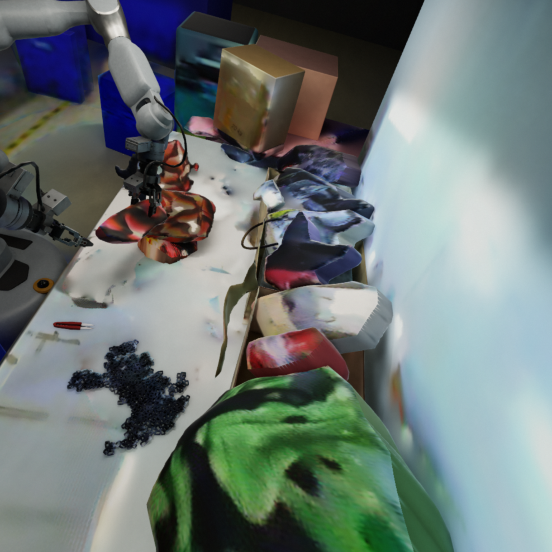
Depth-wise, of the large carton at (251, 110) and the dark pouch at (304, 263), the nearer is the dark pouch.
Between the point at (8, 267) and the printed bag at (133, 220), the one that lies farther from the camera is the point at (8, 267).
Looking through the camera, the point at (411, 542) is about 18.7 inches away.
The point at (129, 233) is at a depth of 42.0 inches.
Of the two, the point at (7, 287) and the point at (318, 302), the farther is the point at (7, 287).
